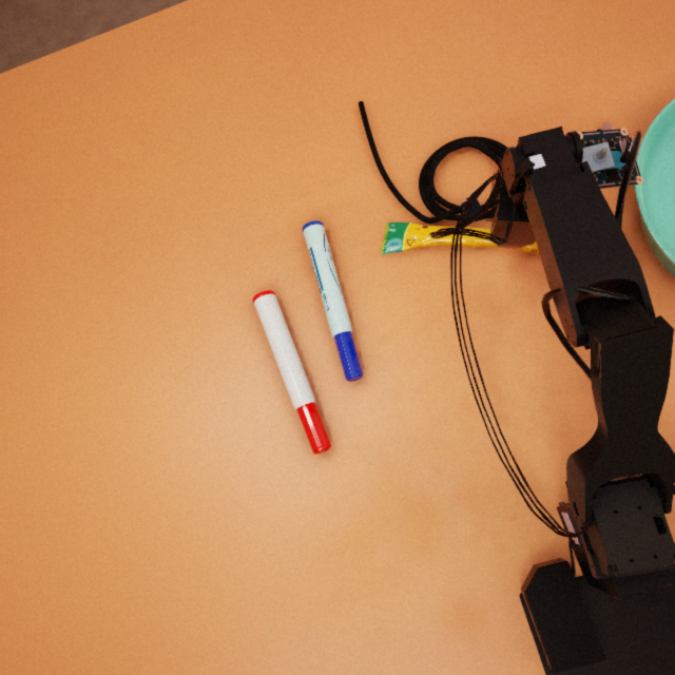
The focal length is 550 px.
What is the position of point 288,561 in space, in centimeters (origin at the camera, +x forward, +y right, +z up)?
(40.2, -3.6, -16.3)

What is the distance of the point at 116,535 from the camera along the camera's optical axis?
0.427 metres

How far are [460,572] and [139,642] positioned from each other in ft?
0.783

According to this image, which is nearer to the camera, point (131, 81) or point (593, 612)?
point (593, 612)

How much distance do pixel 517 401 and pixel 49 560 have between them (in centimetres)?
38.0

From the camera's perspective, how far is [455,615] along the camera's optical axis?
376 millimetres

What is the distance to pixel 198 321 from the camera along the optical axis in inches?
18.22

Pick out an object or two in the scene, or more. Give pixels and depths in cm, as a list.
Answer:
- blue-capped white marker (327, 275): 43.6 cm
- red-capped white marker (293, 384): 41.7 cm
- coiled black cable (427, 194): 45.3 cm

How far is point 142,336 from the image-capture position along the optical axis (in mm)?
467

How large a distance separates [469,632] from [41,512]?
33.8cm

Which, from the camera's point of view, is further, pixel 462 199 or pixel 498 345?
pixel 462 199

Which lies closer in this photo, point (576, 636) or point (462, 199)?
point (576, 636)

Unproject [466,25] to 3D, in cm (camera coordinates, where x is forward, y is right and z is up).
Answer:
(49.5, 11.6, 28.0)

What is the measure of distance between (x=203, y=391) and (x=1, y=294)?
0.219 metres

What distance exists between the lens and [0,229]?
0.519m

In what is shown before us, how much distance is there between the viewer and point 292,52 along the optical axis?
51.8 centimetres

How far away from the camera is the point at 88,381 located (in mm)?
465

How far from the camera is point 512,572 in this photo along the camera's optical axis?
0.378 metres
